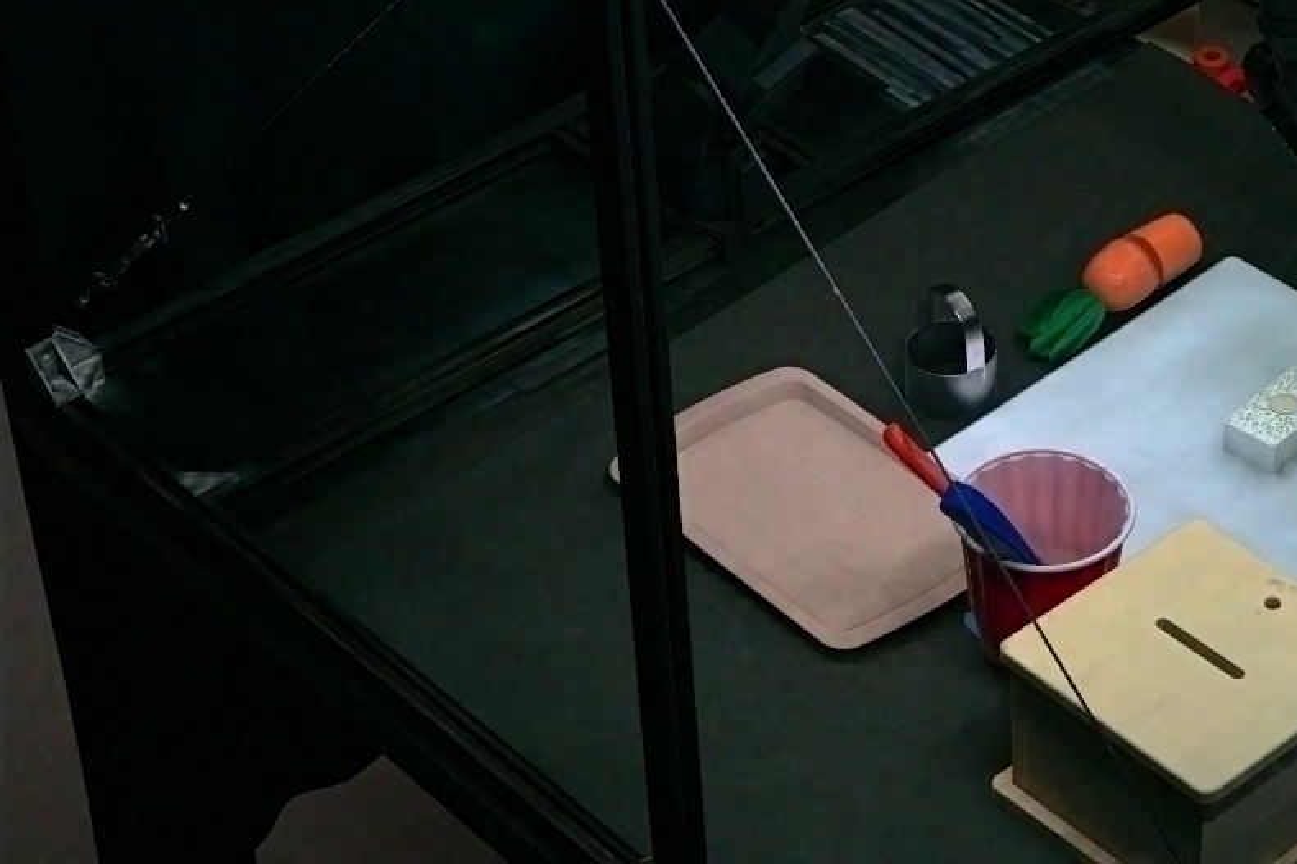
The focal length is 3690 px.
The steel biscuit cutter is approximately 0.06 m in width.
Measured end to end, the steel biscuit cutter is approximately 0.08 m.
A straight line from the orange carrot near <1128, 274> to the steel biscuit cutter near <966, 391> would be 0.14 m long.
The steel biscuit cutter lies at roughly 2.18 m from the camera.
